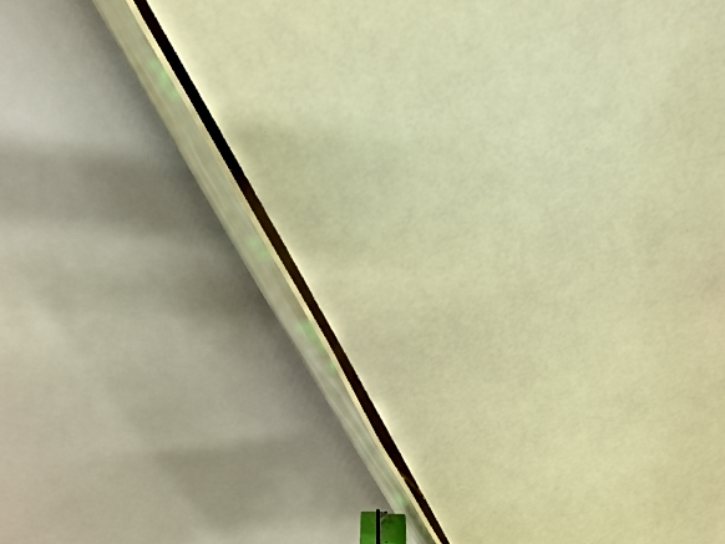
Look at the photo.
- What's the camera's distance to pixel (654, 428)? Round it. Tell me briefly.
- Maybe 13 cm.
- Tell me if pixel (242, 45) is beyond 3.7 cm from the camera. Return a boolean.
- true
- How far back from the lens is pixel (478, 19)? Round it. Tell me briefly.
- 10 cm from the camera.
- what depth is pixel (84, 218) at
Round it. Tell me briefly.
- Maybe 16 cm.
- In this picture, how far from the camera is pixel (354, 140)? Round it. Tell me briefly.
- Somewhere near 10 cm.
